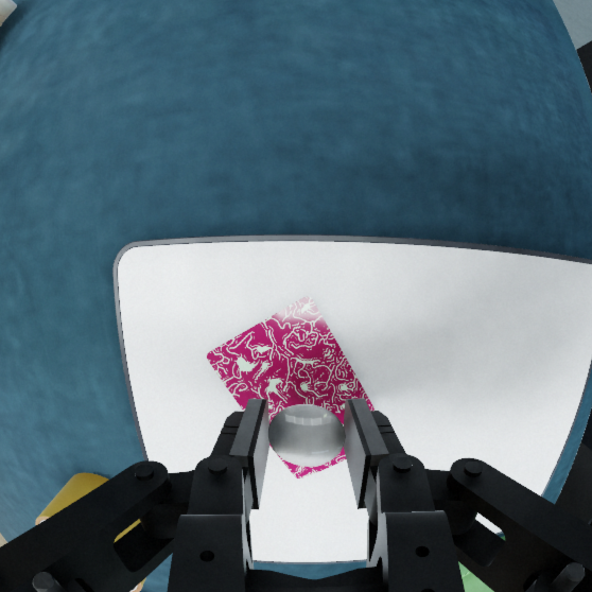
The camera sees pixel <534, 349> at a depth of 5.4 inches.
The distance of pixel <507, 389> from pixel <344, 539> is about 5.6 inches.
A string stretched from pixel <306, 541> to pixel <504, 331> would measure 7.1 inches.
